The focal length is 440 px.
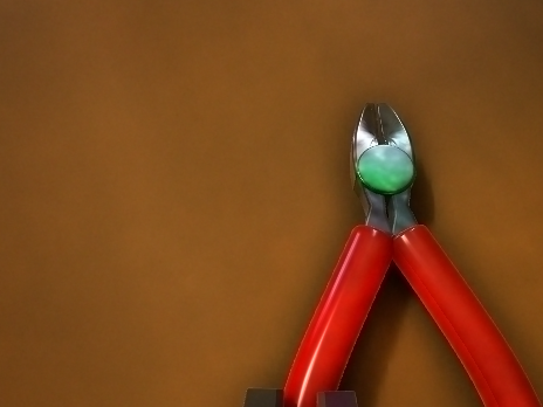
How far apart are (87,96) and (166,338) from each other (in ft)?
0.259

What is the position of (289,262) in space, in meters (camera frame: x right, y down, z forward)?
(0.005, 0.015, 0.113)

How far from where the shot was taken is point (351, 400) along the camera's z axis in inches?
3.02

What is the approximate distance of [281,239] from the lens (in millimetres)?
115

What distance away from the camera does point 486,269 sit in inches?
4.22

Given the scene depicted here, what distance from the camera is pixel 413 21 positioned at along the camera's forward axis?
0.470ft

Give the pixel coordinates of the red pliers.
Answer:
(377, 179)

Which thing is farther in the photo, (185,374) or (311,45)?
(311,45)

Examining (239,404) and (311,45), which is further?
(311,45)

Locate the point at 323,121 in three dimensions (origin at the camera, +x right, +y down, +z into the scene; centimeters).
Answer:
(1.6, -2.4, 13.0)

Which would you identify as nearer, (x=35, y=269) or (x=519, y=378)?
(x=519, y=378)

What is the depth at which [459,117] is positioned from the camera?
0.127 meters

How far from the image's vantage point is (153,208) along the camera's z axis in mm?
122

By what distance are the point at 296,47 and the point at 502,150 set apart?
70 millimetres

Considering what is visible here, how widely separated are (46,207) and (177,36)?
6.7cm

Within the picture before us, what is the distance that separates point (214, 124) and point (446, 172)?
0.068 meters

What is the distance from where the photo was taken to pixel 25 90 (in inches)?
5.65

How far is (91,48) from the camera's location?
0.149 meters
